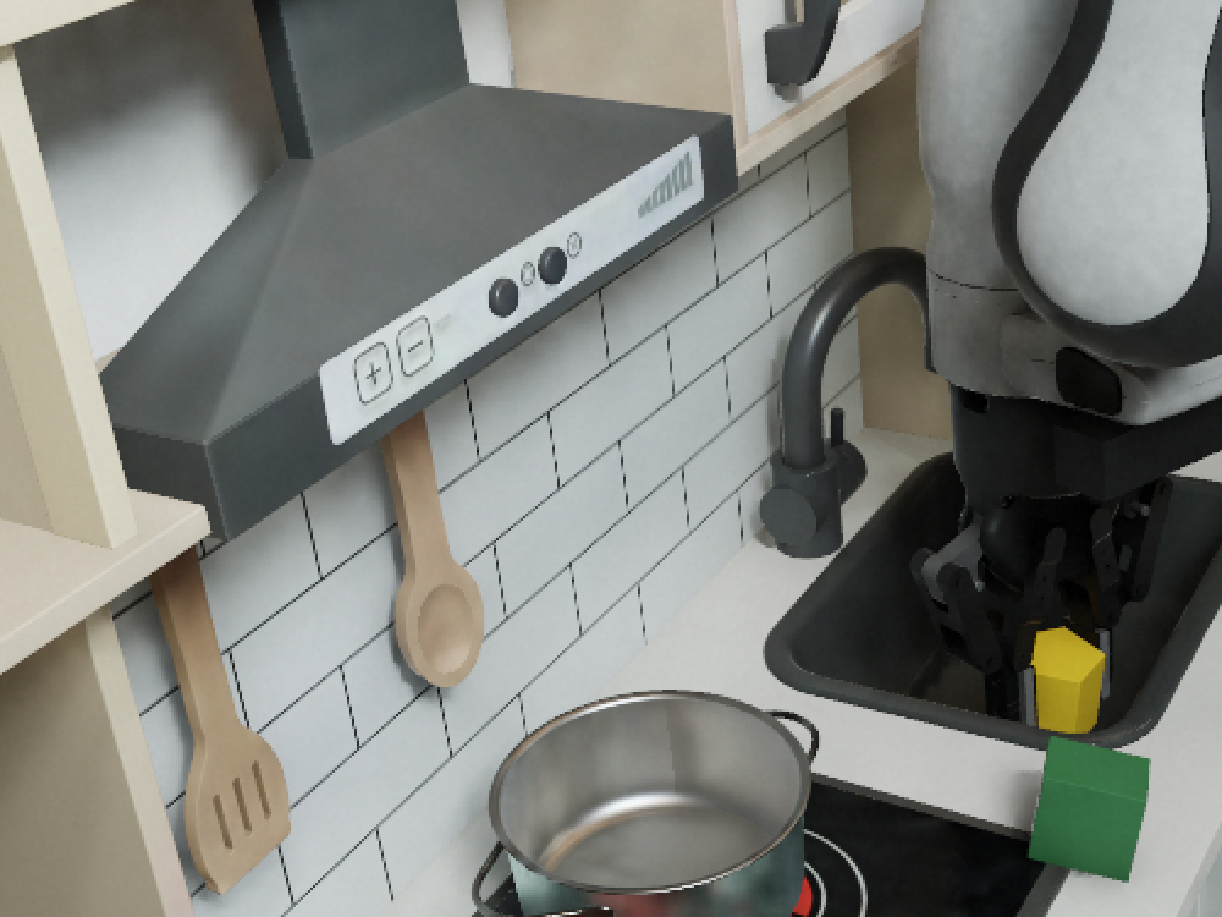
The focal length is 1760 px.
Measure the wooden slotted spatula located at x=235, y=759 to the tap spout located at x=819, y=328, straight line. (in meters)
0.395
Estimate the camera's range to the tap spout located at x=819, y=328. (in meters)
0.860
How wide is the green block located at x=1105, y=832 where the fingers would close on it? (in meters)
0.037
